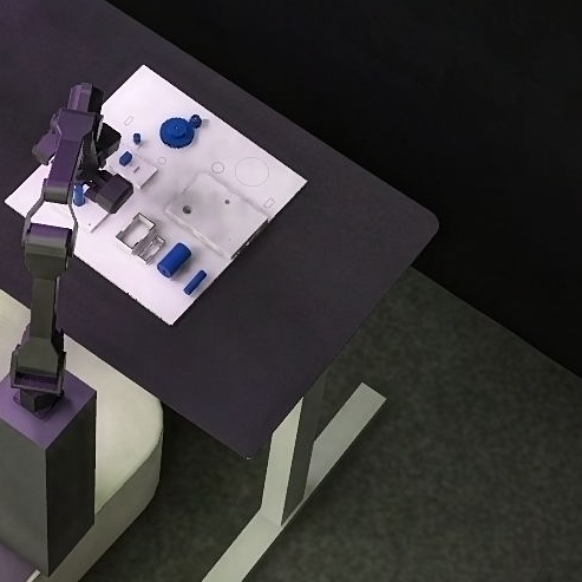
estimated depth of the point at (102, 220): 4.5 metres.
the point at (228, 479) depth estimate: 5.2 metres.
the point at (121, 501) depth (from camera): 4.9 metres.
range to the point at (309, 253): 4.5 metres.
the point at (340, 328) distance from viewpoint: 4.4 metres.
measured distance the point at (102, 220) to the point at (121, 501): 0.7 metres.
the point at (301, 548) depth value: 5.2 metres.
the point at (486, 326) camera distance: 5.4 metres.
